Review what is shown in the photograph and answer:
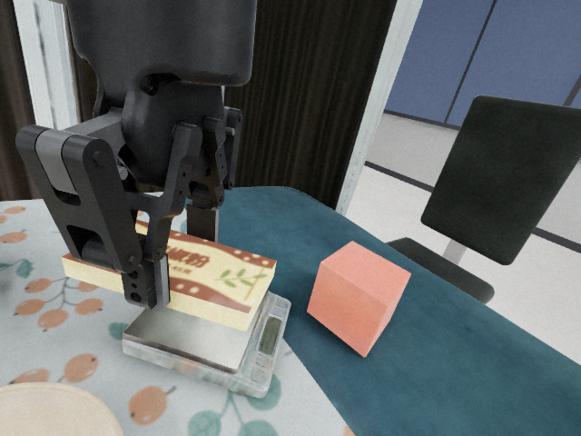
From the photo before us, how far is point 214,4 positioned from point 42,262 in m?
0.331

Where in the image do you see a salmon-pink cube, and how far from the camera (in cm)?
(341, 301), 26.7 cm

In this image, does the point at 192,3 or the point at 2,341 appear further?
the point at 2,341

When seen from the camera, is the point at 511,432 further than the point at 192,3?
Yes

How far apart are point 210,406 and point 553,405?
31.0cm

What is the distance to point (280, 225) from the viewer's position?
47.6cm

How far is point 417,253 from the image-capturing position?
102.9 cm

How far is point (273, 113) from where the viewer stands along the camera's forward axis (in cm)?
71.8

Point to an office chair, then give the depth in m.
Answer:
[481, 212], 0.955 m

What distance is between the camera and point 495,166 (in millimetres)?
910

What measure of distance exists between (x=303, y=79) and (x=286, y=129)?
120mm

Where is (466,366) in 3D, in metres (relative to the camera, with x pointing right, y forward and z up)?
(0.177, 0.279, -0.149)

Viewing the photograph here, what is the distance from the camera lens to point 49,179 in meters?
0.092

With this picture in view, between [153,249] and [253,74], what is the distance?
737mm

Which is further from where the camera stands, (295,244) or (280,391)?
(295,244)

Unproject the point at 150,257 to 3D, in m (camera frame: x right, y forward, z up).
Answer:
(-0.067, 0.132, -0.019)

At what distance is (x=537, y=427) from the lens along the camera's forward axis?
0.235m

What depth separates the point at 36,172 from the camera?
9.2cm

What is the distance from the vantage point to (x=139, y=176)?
0.132m
